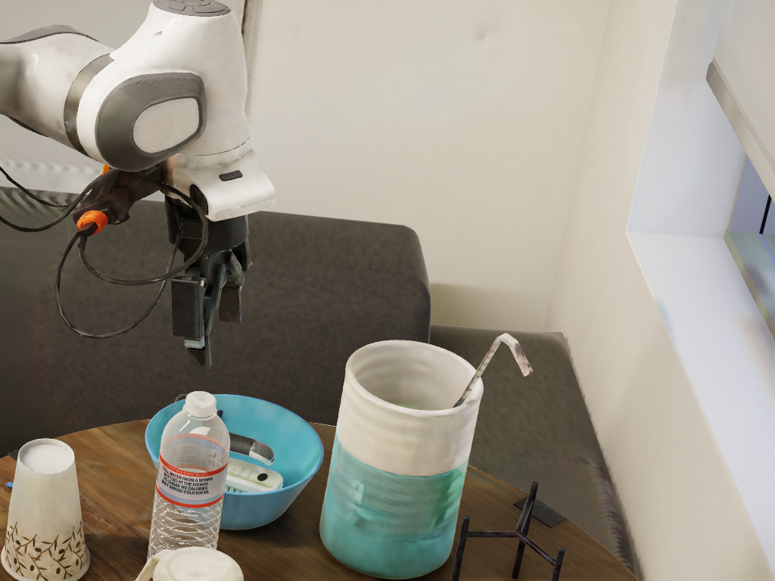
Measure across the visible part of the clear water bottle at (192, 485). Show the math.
Real size ≈ 6.3 cm
Opposite edges: (155, 481), (224, 490)
Size in the image = sqrt((224 - 155)^2 + (490 - 481)^2) = 70 px
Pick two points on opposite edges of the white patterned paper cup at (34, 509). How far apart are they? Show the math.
Real size ≈ 6.5 cm
Opposite edges: (9, 509), (80, 509)
Size in the image = 80 - 9 = 71 px
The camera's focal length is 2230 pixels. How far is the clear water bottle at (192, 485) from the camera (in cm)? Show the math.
Distance = focal length * real size / size in the image = 2230 * 6.3 / 70 = 200.7 cm
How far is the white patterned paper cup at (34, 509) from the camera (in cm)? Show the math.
Distance = focal length * real size / size in the image = 2230 * 6.5 / 71 = 204.2 cm
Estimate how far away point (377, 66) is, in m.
3.516
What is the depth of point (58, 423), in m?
3.267
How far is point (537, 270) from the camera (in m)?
3.731
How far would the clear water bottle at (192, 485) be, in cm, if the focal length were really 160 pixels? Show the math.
Distance = focal length * real size / size in the image = 160 * 6.3 / 70 = 14.4 cm
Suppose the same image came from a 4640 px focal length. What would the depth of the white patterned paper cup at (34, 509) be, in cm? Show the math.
Distance = focal length * real size / size in the image = 4640 * 6.5 / 71 = 424.8 cm
